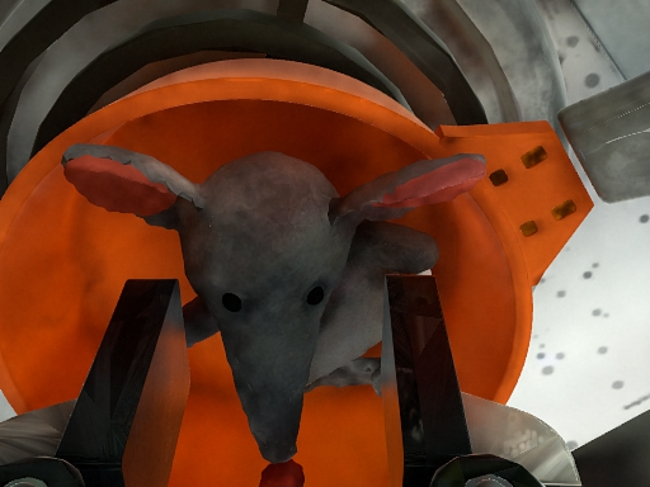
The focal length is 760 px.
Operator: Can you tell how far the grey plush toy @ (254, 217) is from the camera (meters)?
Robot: Approximately 0.103m.
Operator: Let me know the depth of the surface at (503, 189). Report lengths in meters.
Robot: It's roughly 0.109m from the lens.
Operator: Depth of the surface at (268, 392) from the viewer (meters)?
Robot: It's about 0.109m away.
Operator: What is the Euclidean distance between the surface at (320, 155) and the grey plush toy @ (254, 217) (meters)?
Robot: It comes to 0.035m.
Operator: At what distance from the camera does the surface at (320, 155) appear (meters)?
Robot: It's roughly 0.134m from the lens.
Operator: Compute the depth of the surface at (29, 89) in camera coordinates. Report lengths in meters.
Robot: The depth is 0.143m.
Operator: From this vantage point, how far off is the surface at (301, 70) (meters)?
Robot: The surface at (301, 70) sits about 0.113m away.
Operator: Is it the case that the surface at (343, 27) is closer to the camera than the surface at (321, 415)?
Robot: Yes.
